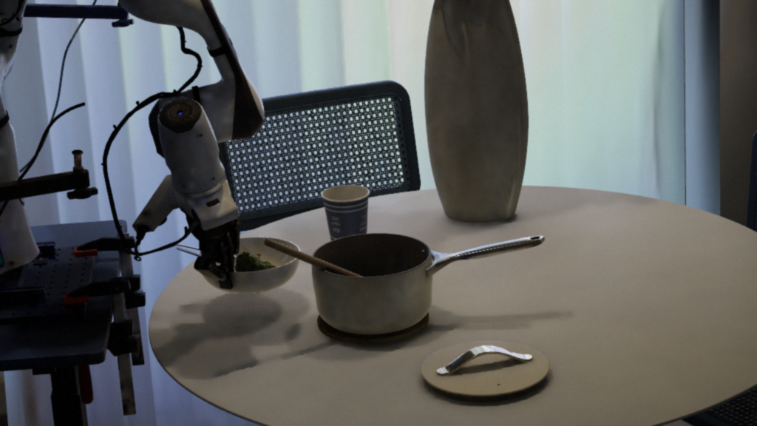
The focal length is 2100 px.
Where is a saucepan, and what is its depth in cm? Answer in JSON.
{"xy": [398, 288], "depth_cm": 340.4}
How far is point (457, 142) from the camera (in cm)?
387.0
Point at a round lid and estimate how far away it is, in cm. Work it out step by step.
Location: (467, 372)
Edges: (420, 371), (548, 371)
Size in the image = 548 - 420 = 128 px
Physical size ≈ 20.0 cm
Depth = focal length · physical size / size in the image = 2100 · 20.0 / 128 = 328.1 cm
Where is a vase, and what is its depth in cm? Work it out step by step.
Location: (474, 46)
Edges: (425, 111), (528, 111)
Size in the image = 528 - 425 = 103 px
Physical size ≈ 19.1 cm
Depth = focal length · physical size / size in the image = 2100 · 19.1 / 103 = 389.4 cm
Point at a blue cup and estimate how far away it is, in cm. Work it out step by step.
Location: (340, 217)
Edges: (326, 215), (368, 206)
Size in the image = √((368 - 326)² + (215 - 206)²) = 43 px
Physical size ≈ 7.8 cm
Depth = focal length · physical size / size in the image = 2100 · 7.8 / 43 = 380.9 cm
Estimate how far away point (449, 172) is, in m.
3.904
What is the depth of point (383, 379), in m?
3.309
